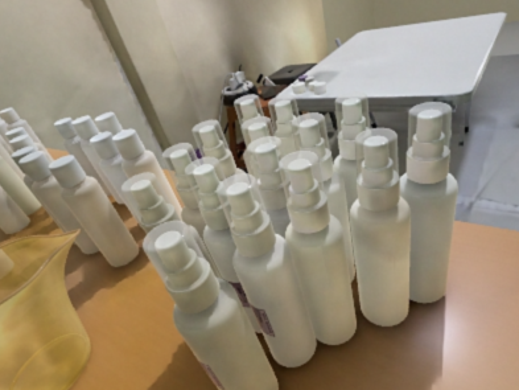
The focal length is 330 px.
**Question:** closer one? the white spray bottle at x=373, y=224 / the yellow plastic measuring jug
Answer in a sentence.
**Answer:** Comparing how far the white spray bottle at x=373, y=224 and the yellow plastic measuring jug are from the camera, the nearer is the white spray bottle.

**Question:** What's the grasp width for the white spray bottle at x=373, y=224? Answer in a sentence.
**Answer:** The white spray bottle at x=373, y=224 has a width of 3.5 centimeters.

